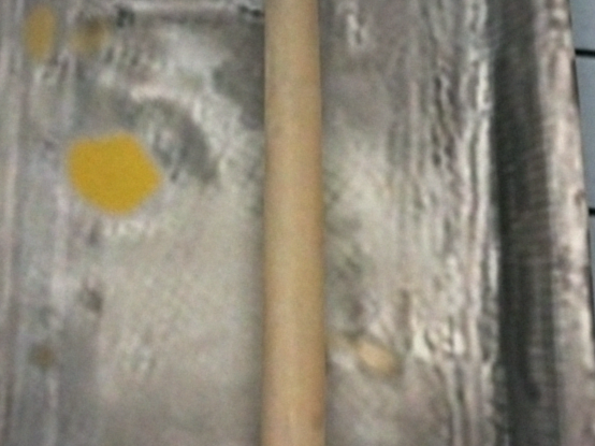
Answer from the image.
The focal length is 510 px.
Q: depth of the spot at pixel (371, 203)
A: 0.148 m.
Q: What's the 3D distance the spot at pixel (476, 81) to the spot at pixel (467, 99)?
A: 0.006 m.
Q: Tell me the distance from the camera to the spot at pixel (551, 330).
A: 0.127 m.
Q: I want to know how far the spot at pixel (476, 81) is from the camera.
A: 0.154 m.
